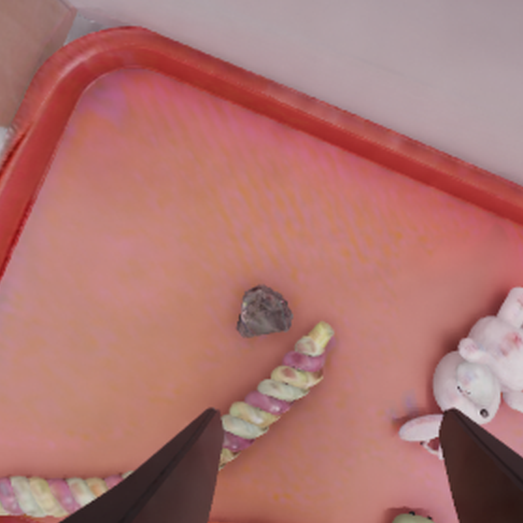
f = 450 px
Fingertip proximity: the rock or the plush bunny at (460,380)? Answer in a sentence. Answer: Looking at the rock and the plush bunny, the one closer to the robot's fingers is the rock.
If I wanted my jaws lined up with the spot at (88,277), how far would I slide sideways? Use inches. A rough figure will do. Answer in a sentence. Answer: Measured sideways from the fingers, the position of the spot at (88,277) is 5 inches left.
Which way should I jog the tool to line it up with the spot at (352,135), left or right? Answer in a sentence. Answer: To grasp the spot at (352,135), the jaws have to slide right.
